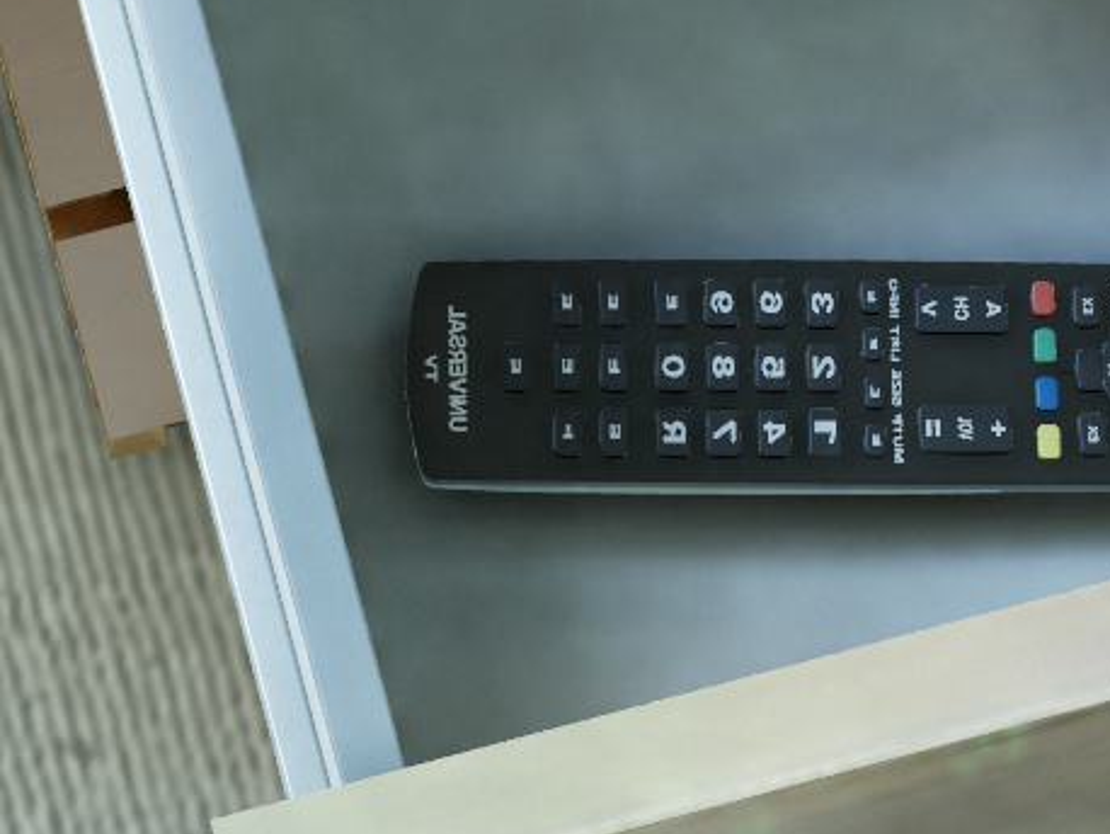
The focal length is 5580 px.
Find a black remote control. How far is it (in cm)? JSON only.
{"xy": [558, 398], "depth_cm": 116.3}
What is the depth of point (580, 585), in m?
1.180
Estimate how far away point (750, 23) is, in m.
1.217
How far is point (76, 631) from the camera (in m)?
1.705
